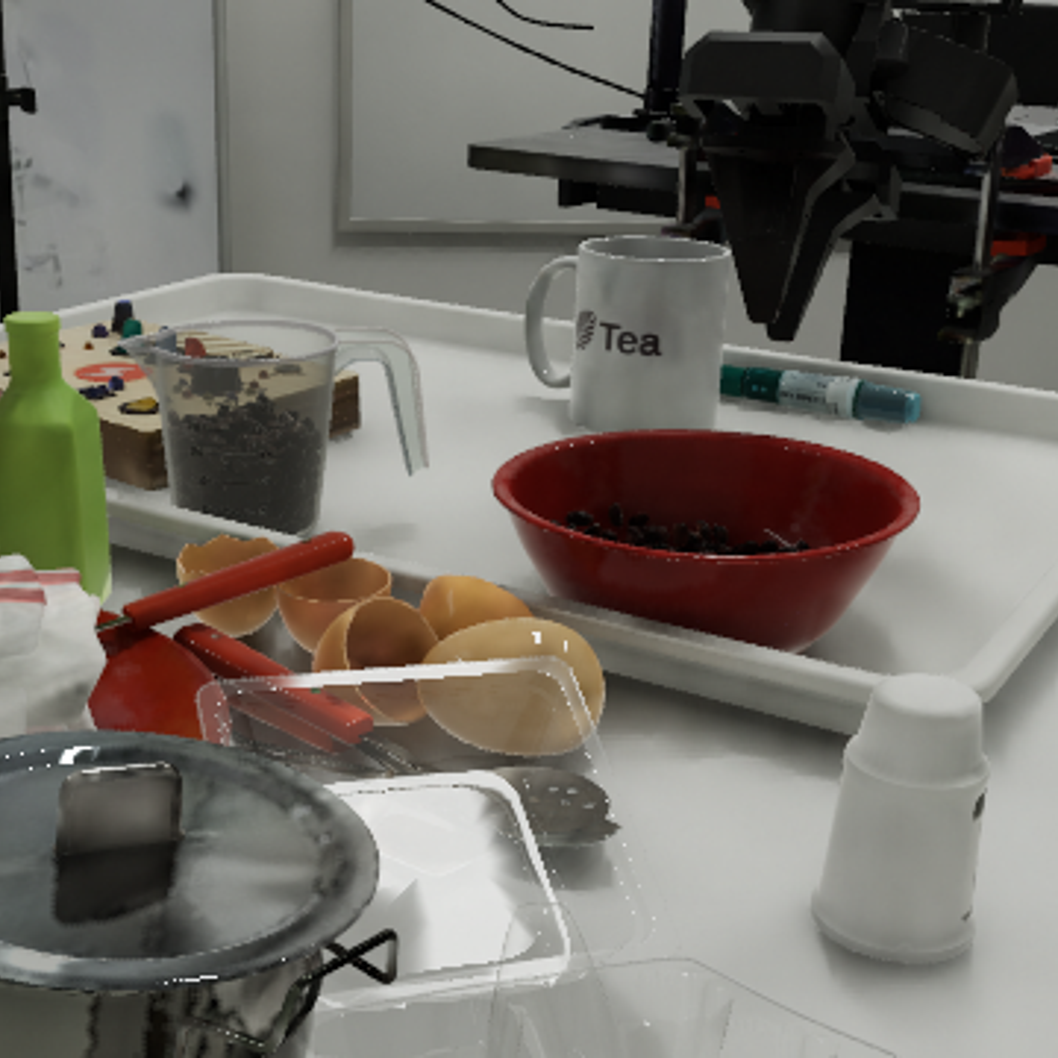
width of the white bottle @ x=883, y=809, in inches?
=> 1.5 inches.
how long the white bottle @ x=883, y=809 is, in inches?
=> 3.1 inches.
Estimate the true distance between the white bottle @ x=883, y=809 and the clear jug @ x=248, y=409. [inches]
=> 14.1 inches.
Which of the white bottle @ x=883, y=809 and the clear jug is at the front, depth-wise?
=> The white bottle.
